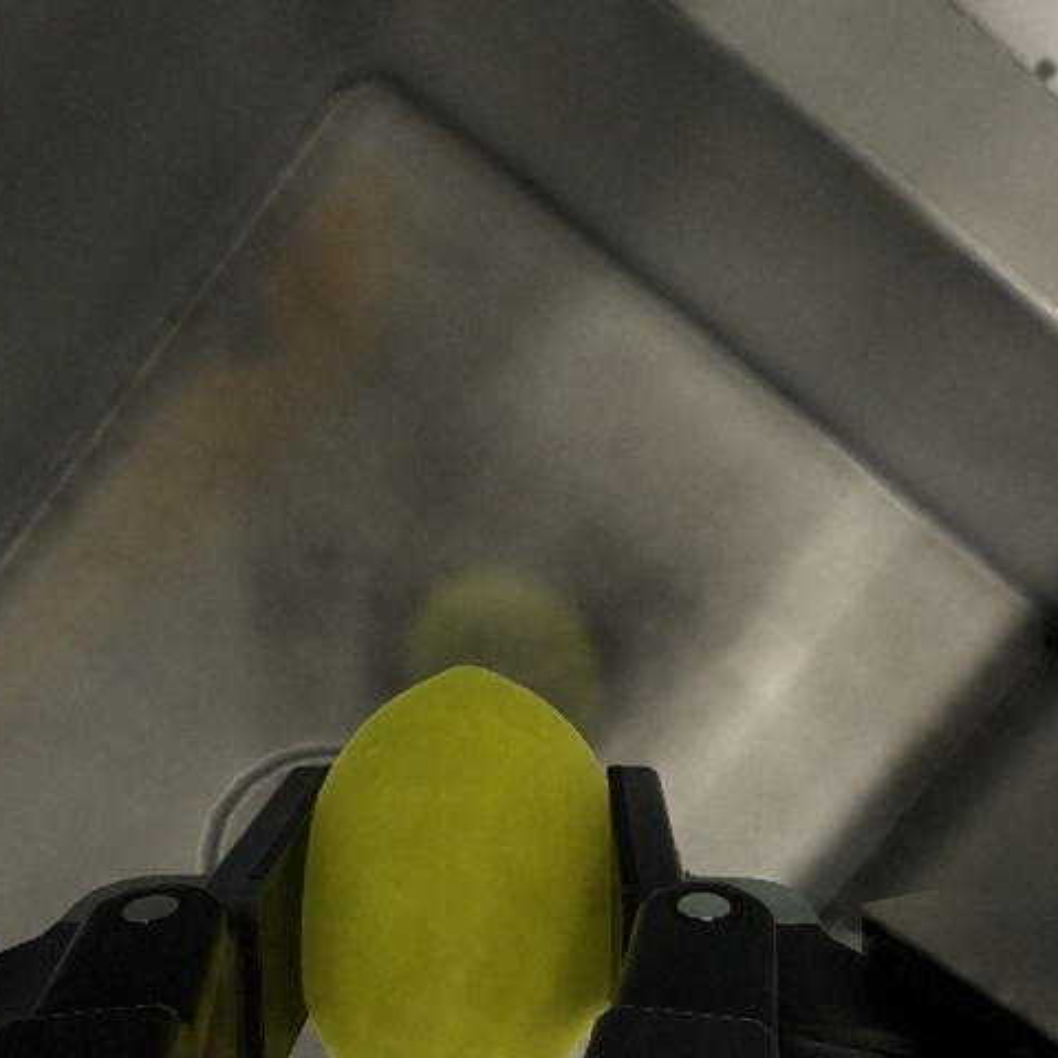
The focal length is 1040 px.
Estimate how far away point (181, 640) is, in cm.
16.1
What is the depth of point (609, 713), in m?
0.163
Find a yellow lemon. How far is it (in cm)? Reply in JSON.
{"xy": [481, 832], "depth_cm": 10.7}
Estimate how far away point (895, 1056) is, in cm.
7.9
